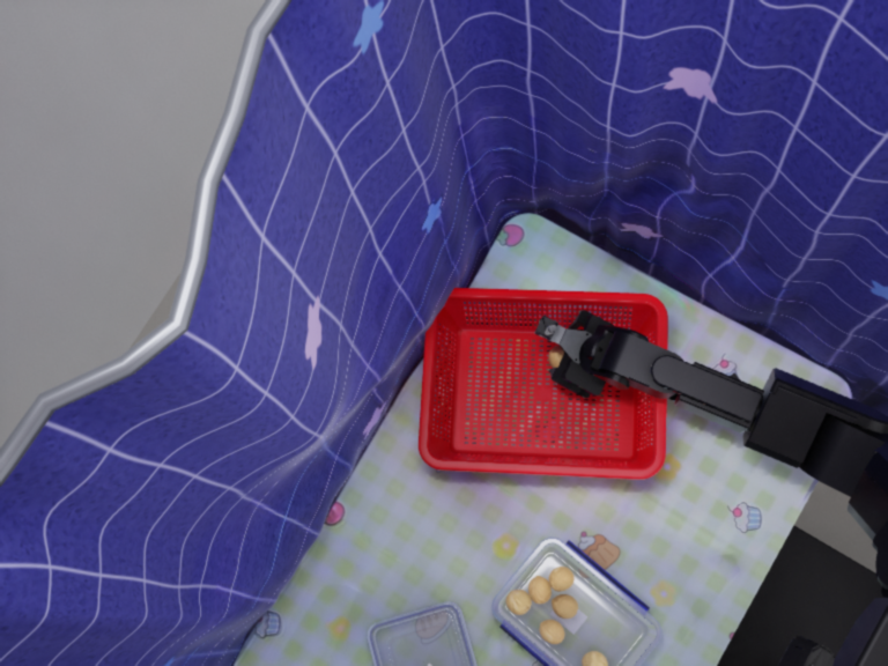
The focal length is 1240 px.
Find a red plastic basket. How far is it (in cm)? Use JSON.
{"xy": [650, 464], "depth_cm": 174.6}
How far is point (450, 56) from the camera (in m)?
1.336
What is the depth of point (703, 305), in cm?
189.7
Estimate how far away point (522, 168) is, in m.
1.721
